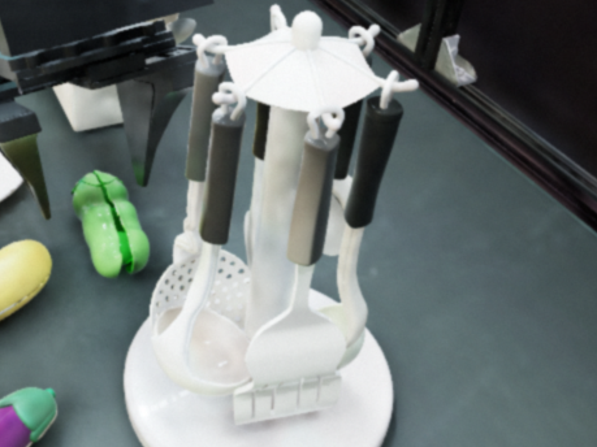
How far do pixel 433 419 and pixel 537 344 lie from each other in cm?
8.7

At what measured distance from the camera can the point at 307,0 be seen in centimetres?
76.1

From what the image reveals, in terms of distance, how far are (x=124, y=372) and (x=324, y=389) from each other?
114 millimetres

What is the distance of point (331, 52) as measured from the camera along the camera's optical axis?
29.3cm

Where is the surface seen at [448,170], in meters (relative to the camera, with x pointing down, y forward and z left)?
(-0.038, 0.586, -0.106)

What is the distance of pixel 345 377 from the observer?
1.379ft

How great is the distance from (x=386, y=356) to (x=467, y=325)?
57mm

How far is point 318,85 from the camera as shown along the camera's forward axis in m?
0.282

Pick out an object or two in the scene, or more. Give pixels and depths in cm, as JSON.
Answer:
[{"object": "toy ladle", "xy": [212, 359], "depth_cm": 39.0}, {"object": "toy turner", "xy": [318, 342], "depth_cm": 34.9}]

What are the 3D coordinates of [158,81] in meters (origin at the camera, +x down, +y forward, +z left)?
(-0.074, 0.414, 0.073)

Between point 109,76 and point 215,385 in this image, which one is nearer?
point 215,385

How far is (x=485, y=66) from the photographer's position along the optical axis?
62.4 cm

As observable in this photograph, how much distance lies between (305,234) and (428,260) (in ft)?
0.736

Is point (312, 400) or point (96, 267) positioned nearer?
point (312, 400)

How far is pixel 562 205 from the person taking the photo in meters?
0.573

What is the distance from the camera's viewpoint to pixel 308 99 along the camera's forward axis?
0.922ft

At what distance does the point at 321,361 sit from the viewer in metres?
0.354

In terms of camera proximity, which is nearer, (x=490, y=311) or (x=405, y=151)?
(x=490, y=311)
